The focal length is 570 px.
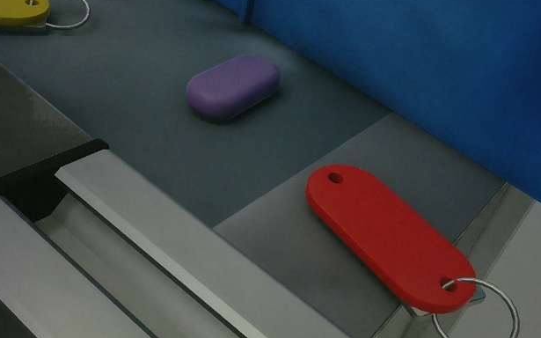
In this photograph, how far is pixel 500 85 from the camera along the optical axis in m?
0.158

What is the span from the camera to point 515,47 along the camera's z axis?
5.98 inches

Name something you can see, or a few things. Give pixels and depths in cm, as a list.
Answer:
- purple rounded block (213, 89): 15.8 cm

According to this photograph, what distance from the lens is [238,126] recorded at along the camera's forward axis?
0.162 m

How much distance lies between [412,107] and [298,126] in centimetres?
3.9

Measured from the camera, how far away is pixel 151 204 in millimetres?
88

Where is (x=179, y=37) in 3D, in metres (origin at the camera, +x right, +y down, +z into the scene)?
(-0.031, -0.044, 0.195)

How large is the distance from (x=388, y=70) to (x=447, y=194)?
0.047m

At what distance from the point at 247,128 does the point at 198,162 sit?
0.022 metres

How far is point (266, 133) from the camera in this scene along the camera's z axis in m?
0.162

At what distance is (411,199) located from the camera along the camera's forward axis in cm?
15.2

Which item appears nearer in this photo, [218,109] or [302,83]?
[218,109]

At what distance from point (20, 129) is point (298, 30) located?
0.106 meters

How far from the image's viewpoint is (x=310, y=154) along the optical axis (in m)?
0.159

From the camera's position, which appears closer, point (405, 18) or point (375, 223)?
point (375, 223)

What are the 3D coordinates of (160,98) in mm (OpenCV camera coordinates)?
(-31, -20, 165)

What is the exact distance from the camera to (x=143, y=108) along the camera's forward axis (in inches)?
6.26

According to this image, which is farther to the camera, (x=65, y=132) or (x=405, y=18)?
(x=405, y=18)
